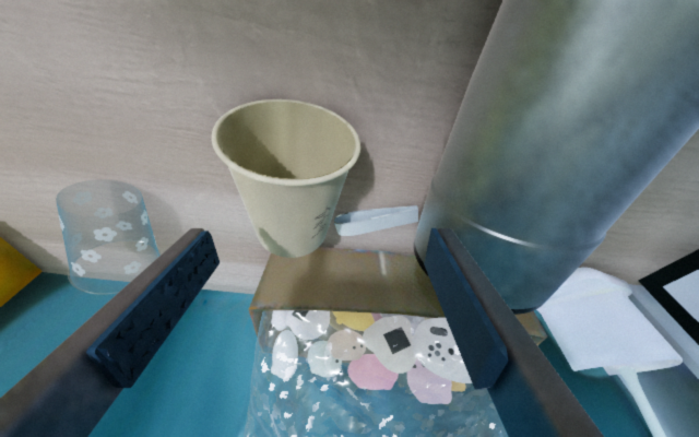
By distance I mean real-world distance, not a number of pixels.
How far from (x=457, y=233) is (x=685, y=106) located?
0.078 meters

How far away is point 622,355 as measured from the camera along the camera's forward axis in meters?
0.225

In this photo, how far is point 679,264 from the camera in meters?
0.240

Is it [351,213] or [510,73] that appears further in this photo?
[351,213]

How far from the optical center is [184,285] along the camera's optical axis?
0.278 feet

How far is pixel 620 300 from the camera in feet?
0.821

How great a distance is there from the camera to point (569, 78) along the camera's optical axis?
0.240 feet

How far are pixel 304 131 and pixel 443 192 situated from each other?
9.6cm

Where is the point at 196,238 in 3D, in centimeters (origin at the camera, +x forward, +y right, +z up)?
(9.5, -6.2, -0.8)

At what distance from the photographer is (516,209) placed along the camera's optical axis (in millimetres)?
98

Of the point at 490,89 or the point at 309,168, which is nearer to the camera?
the point at 490,89

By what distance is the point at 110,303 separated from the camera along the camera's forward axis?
6.7 centimetres

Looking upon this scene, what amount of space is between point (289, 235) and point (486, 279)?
103 millimetres

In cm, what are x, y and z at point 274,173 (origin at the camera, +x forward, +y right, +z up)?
(17.2, -5.5, 3.3)

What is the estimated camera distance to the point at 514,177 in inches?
3.66

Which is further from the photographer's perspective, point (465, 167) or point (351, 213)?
point (351, 213)

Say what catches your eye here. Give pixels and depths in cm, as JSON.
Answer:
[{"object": "paper cup", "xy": [308, 150], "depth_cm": 16.4}, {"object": "clear plastic cup", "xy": [121, 227], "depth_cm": 17.3}]

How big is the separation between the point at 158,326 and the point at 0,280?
35.2 cm
